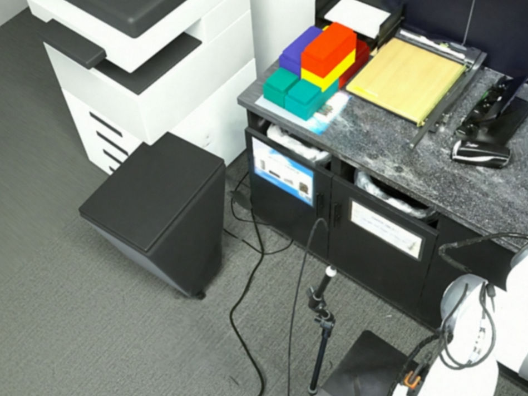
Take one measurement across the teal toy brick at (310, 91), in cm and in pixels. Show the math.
Actual span ≈ 12.1 cm
Edge pixels: (299, 80), (323, 104)
Apparent span = √((323 - 299)² + (104 - 80)²) = 34 px
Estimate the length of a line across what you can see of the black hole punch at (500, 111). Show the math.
Actual span ≈ 15.7 cm
Edge pixels: (481, 97), (520, 125)
Apparent span = √((520 - 481)² + (125 - 97)²) = 48 px
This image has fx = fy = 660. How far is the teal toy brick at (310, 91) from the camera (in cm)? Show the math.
Depth = focal length × actual span / apparent span = 660 × 12.1 / 34 = 234.9 cm
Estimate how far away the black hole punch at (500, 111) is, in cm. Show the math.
Depth = focal length × actual span / apparent span = 660 × 15.7 / 48 = 215.9 cm
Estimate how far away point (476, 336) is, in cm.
115.2
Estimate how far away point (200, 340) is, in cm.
273.1
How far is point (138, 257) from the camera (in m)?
2.62
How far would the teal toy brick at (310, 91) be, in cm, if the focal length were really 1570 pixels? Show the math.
Depth = focal length × actual span / apparent span = 1570 × 12.1 / 34 = 558.7 cm
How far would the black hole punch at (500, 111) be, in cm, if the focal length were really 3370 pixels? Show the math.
Depth = focal length × actual span / apparent span = 3370 × 15.7 / 48 = 1102.3 cm
